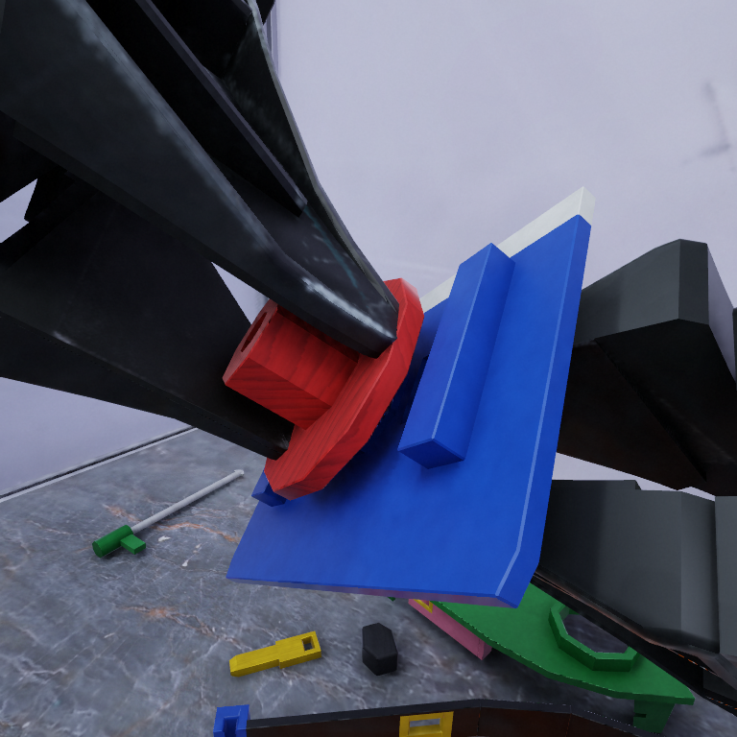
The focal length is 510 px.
[INFO] Euclidean the latch bolt located at (270, 657)–the rod located at (106, 543) (metres): 0.20
[INFO] range to the rod located at (106, 543) (metres): 0.47
[INFO] the latch bolt located at (270, 657) depth (from camera) (metres): 0.37
[INFO] nearest to cam (the damper wheel located at (330, 395)|the black hexagonal block located at (372, 650)): damper wheel
